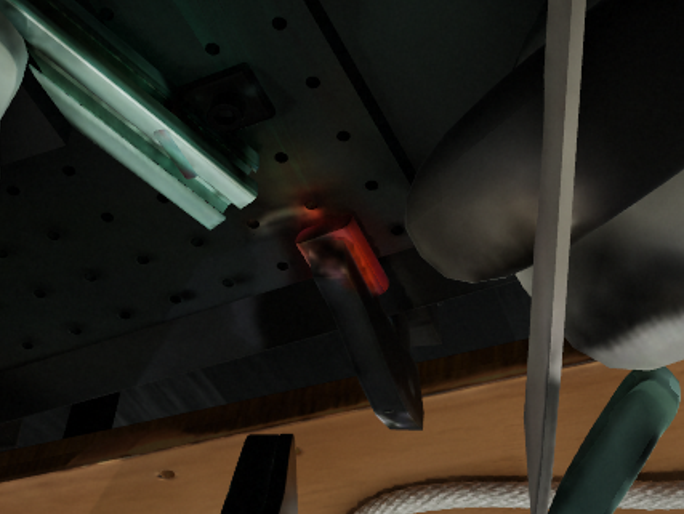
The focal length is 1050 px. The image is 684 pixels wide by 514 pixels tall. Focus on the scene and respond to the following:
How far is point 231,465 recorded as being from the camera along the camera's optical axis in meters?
0.619

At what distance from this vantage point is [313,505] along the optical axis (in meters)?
0.647

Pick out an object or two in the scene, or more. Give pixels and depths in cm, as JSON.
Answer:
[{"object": "rounded white headgear", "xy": [651, 55], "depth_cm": 20.3}]

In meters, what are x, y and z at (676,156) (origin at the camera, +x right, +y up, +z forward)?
(0.068, 0.020, 0.211)

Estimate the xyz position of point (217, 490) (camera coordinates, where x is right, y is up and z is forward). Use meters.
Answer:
(-0.076, -0.142, 0.639)

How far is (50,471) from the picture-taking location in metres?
0.633

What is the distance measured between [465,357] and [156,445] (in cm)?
18.9

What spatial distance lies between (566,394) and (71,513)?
32.0cm

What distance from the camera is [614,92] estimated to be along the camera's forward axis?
209 millimetres

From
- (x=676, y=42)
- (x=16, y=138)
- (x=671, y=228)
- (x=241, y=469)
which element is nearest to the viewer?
(x=241, y=469)

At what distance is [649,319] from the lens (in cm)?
24.6

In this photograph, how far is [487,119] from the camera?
22.8 centimetres

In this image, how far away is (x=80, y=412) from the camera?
1.431 meters

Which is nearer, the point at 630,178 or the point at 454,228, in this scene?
the point at 630,178

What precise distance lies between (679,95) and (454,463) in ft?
1.426

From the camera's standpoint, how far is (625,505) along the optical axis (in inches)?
23.78

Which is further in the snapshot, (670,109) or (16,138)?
(16,138)
